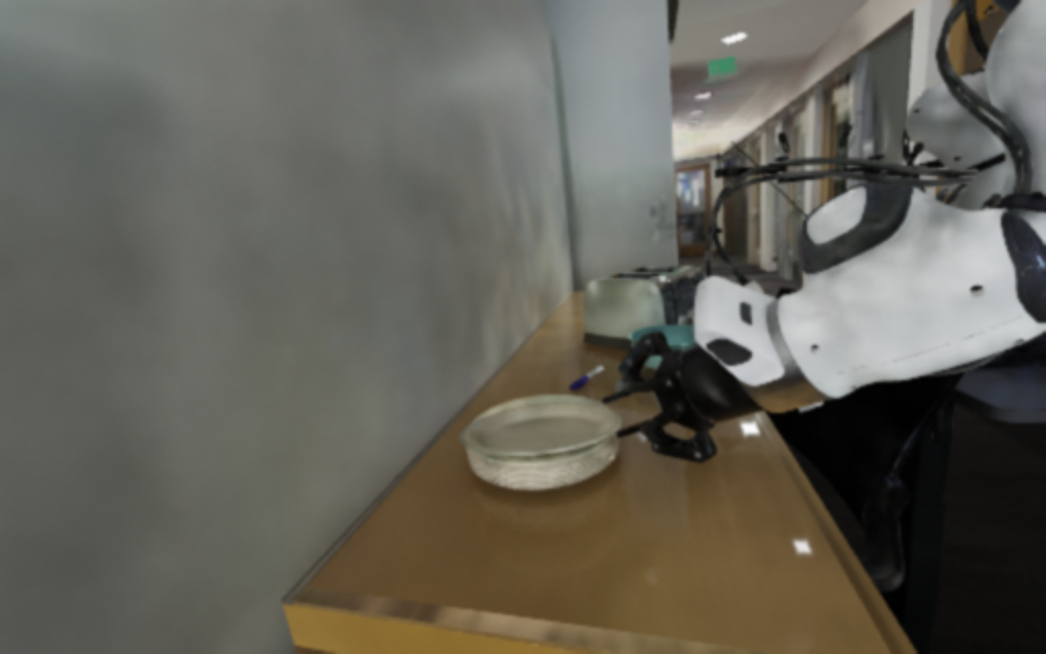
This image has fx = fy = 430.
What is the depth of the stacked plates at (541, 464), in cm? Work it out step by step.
Physical size: about 19.0 cm
Opposite edges: (473, 471), (614, 458)
Size in pixels = sqrt((614 - 473)^2 + (471 - 458)^2) = 142 px
Depth = focal length * physical size / size in pixels = 430 * 19.0 / 142 = 57.5 cm
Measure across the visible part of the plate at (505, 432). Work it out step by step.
Physical size: about 21.7 cm
Opposite edges: (459, 438), (622, 421)
Size in pixels = sqrt((622 - 459)^2 + (438 - 421)^2) = 164 px
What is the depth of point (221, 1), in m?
0.444
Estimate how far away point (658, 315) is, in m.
1.037
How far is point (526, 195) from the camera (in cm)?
158.6
